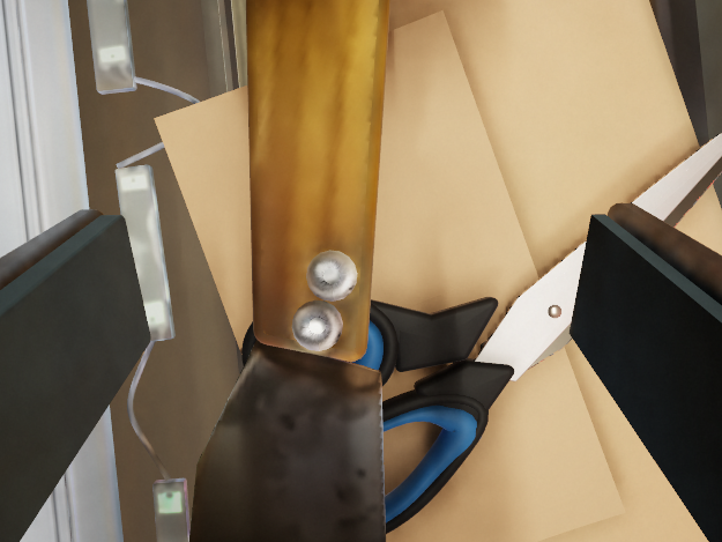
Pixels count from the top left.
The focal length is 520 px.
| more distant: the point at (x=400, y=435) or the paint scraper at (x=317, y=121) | The point at (x=400, y=435) |
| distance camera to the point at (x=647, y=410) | 0.061 metres |
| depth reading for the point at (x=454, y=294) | 0.184 metres |
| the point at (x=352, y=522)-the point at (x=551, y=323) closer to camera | The point at (x=352, y=522) |
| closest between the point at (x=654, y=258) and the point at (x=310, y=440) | The point at (x=654, y=258) |
